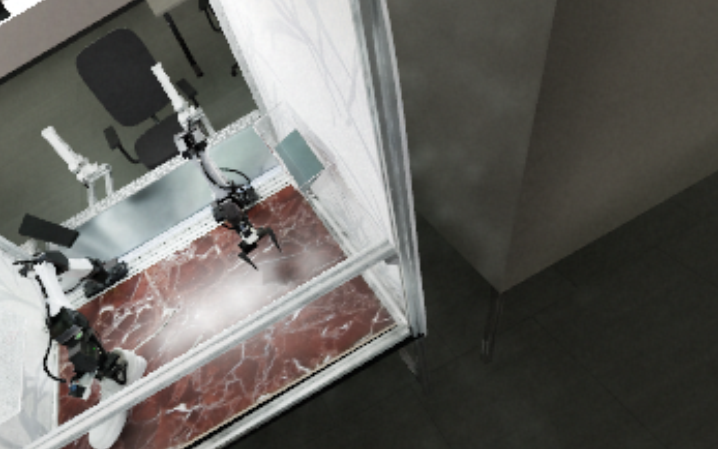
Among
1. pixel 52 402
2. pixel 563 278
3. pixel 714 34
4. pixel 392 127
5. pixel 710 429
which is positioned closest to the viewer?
pixel 392 127

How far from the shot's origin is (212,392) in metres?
1.063

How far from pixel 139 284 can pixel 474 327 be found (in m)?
1.447

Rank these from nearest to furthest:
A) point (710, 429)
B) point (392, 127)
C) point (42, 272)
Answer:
point (392, 127)
point (42, 272)
point (710, 429)

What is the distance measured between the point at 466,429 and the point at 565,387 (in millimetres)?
403

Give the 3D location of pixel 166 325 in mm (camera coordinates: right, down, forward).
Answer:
(-695, 360, 1215)

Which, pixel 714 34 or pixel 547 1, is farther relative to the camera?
pixel 714 34

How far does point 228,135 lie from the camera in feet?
5.970

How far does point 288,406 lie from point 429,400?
82.9cm

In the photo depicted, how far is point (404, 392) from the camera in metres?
1.742

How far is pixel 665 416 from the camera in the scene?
162.3 cm

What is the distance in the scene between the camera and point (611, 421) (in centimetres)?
162.5

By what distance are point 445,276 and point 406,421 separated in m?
0.702

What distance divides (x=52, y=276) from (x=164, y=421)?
0.542 metres

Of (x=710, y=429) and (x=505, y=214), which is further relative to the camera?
(x=710, y=429)

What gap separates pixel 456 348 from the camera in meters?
1.832

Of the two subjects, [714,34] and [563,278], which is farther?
[563,278]

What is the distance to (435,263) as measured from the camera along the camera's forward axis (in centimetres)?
209.7

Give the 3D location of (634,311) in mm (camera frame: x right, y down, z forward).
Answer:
(1012, 355, 1852)

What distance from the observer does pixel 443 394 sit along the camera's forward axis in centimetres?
172.4

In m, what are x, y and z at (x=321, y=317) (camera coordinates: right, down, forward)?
(-0.146, 0.286, 1.165)

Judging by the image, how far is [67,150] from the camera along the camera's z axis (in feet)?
5.174

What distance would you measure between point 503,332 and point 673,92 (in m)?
1.187
